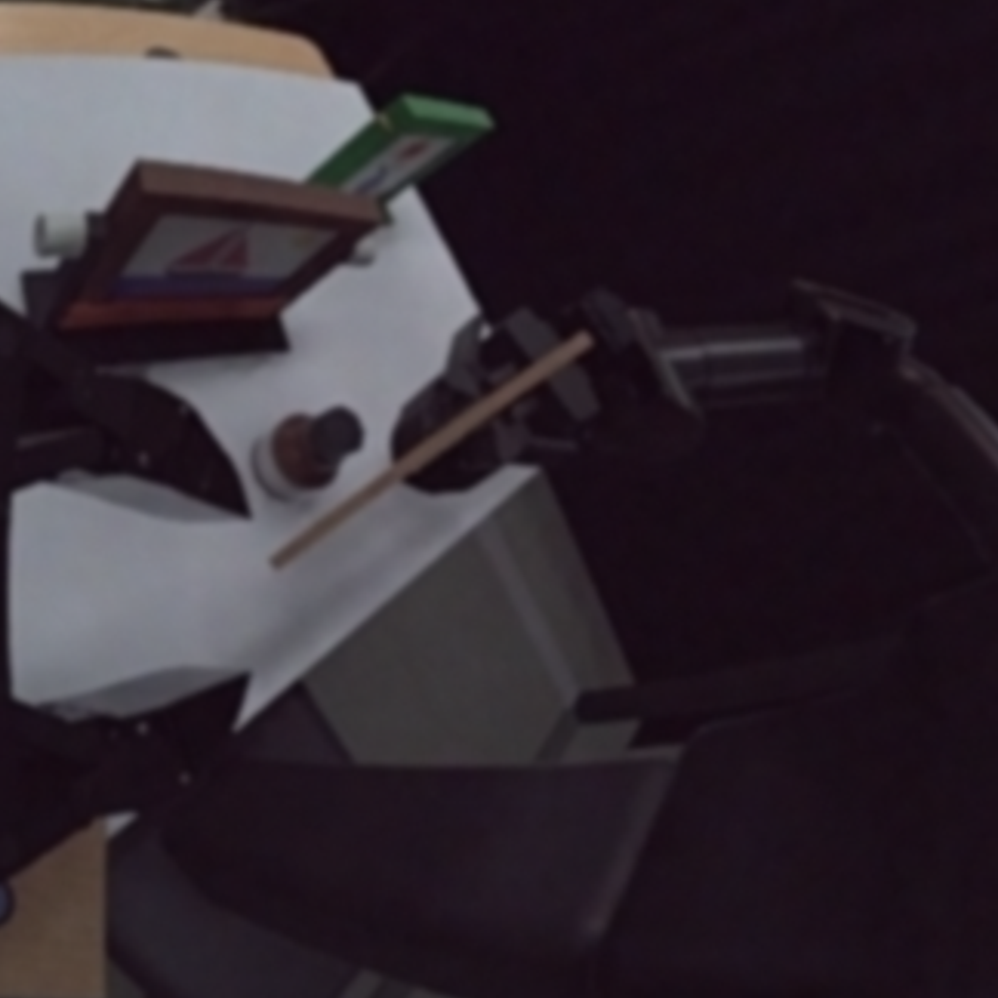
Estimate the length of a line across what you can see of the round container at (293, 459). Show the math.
Real size ≈ 4.9 cm
Edges: (268, 429), (318, 489)
Size in pixels = √((318 - 268)² + (489 - 429)²) = 78 px
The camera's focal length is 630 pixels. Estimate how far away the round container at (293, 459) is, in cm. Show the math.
Distance from the camera = focal length × real size / size in pixels = 630 × 4.9 / 78 = 39.6 cm
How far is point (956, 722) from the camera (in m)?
0.23
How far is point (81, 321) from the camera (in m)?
0.29
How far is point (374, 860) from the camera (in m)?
0.42
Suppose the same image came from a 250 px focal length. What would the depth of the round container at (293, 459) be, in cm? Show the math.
Distance from the camera = focal length × real size / size in pixels = 250 × 4.9 / 78 = 15.7 cm
